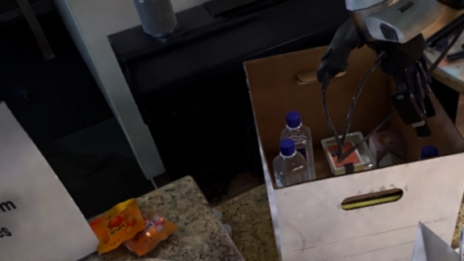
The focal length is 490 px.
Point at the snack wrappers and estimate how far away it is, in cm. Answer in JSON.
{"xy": [162, 231], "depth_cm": 88.2}
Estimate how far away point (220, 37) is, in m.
1.800
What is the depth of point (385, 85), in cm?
109.8
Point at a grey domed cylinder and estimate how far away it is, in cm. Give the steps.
Position in the image: (154, 23)
Endpoints: (138, 15), (171, 3)
Span in the image = √((171 - 138)² + (15 - 3)²) = 35 px
Real span ≈ 12.7 cm
Depth = focal length · real span / span in the image = 490 · 12.7 / 35 = 177.8 cm
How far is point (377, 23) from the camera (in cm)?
63.4
